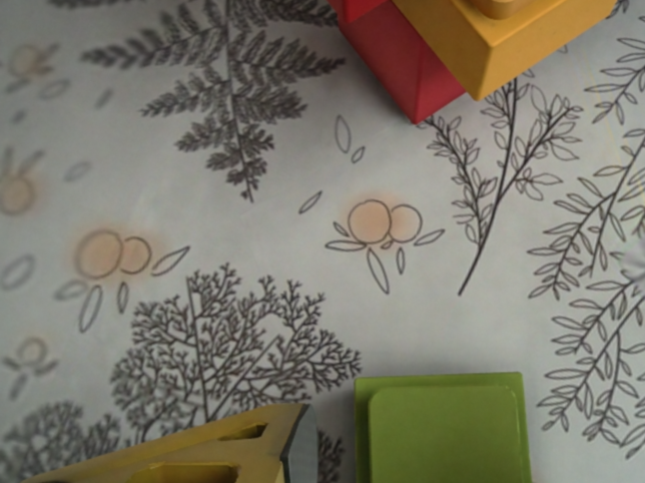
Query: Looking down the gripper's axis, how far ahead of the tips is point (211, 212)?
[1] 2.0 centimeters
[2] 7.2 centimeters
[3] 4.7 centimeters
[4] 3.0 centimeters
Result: 2
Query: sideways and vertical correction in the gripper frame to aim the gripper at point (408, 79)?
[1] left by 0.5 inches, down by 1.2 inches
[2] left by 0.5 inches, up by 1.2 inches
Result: 2
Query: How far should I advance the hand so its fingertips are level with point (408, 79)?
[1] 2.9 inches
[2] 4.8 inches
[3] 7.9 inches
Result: 1
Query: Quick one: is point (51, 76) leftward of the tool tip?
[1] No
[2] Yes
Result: 2
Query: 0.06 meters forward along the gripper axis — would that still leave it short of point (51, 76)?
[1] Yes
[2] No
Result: 1
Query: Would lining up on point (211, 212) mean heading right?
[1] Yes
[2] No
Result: 2
